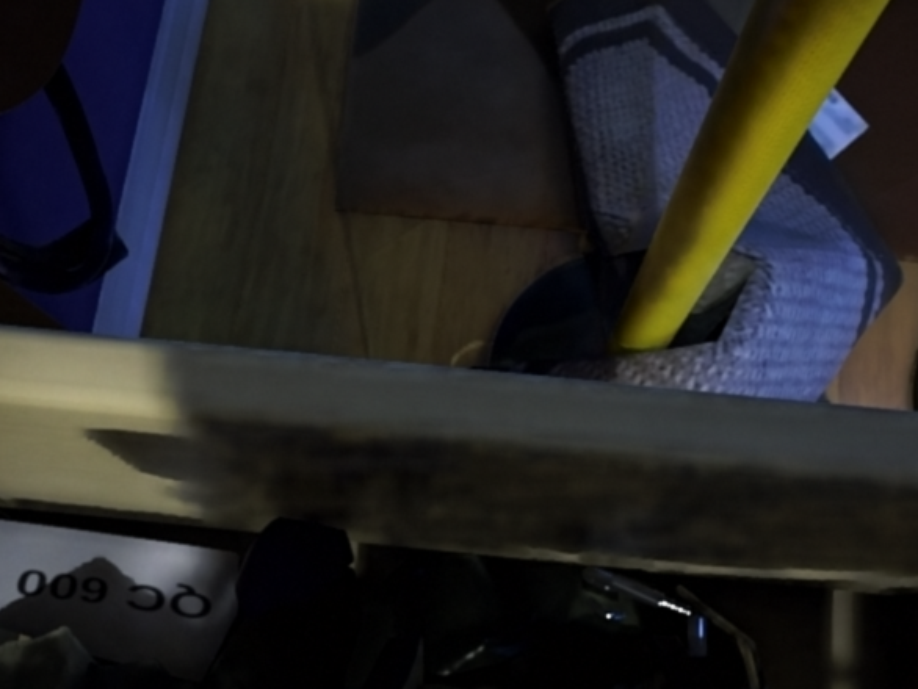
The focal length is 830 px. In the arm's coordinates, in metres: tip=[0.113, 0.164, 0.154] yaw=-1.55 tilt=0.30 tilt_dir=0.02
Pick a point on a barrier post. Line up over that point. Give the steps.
Barrier post: pixel (809, 19)
Going straight down, the gripper lands at: (518, 670)
Error right in the image ≈ 0.152 m
Error up in the image ≈ 0.313 m
Image right, in the arm's axes = (cos(yaw), sin(yaw)) = (cos(-1.55), sin(-1.55)) = (0.021, -1.000)
Image up, in the arm's axes = (-sin(yaw), cos(yaw)) = (1.000, 0.021)
Move = error right * image right + error up * image up = 0.152 * (0.021, -1.000) + 0.313 * (1.000, 0.021) = (0.316, -0.145) m
Goal = tip + move = (0.113, 0.164) + (0.316, -0.145) = (0.429, 0.019) m
Length of the move = sqrt(0.316^2 + (-0.145)^2) = 0.348 m
Lined up to begin with (within 0.02 m)? 0.348 >= 0.02, so no
